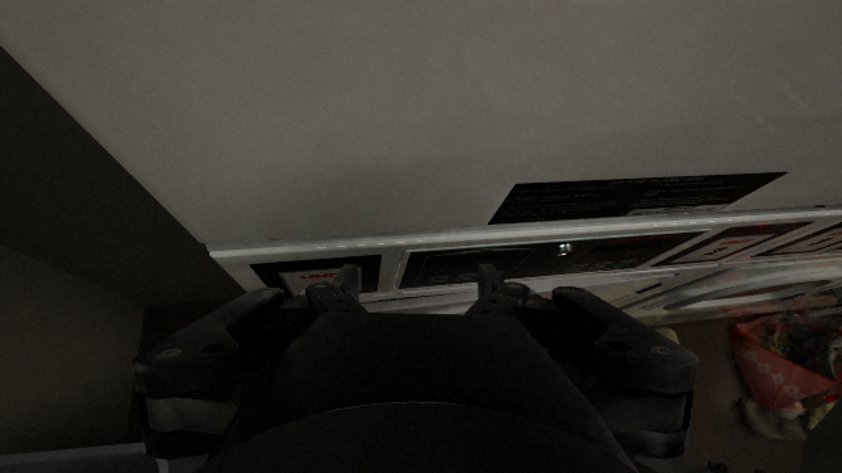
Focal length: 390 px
Measured at the fingertips, my distance to the spot at pixel column 461, row 272 is 27 cm.
The lateral move that lines the hand up with the spot at pixel column 291, row 275 is 13 cm left.
To be in line with the spot at pixel column 469, row 266, the fingertips should slide 6 cm right.
Along the tool axis, the spot at pixel column 469, row 266 sits beyond the tool tip by 23 cm.
